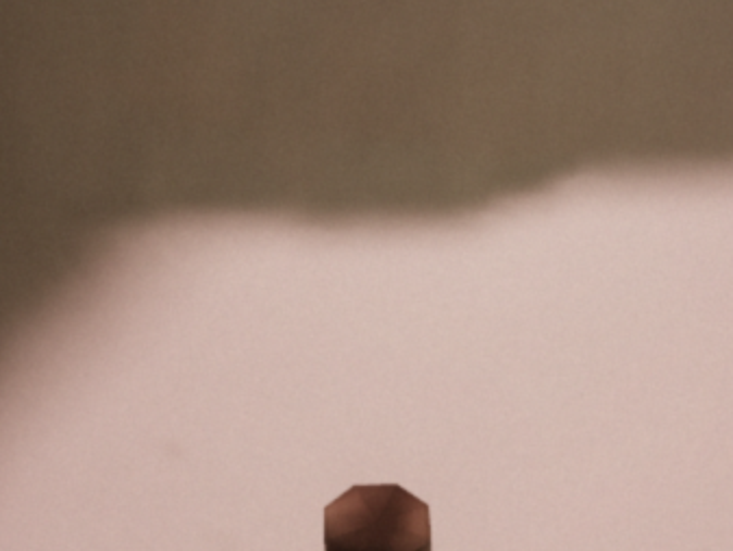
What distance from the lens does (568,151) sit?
170 mm

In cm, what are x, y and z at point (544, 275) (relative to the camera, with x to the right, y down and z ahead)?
(1.9, 0.0, 17.7)

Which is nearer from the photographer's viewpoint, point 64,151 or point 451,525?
point 64,151

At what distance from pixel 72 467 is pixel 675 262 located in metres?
0.072

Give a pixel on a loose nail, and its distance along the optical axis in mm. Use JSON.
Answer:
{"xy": [368, 525], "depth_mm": 85}

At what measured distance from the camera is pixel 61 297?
17.8 centimetres

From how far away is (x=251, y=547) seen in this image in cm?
19.3

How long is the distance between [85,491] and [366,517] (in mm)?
110

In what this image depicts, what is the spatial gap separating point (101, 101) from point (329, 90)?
0.024m

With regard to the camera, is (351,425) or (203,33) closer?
(203,33)

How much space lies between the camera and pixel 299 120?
169 millimetres

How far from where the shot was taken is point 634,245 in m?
0.175

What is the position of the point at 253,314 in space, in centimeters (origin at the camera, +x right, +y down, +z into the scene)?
(-1.2, 0.4, 17.9)

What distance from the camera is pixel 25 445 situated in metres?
0.187

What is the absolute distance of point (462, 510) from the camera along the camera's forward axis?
190 millimetres

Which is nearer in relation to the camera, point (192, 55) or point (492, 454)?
point (192, 55)

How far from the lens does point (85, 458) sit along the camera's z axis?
187 mm

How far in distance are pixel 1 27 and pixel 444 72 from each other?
0.045 m
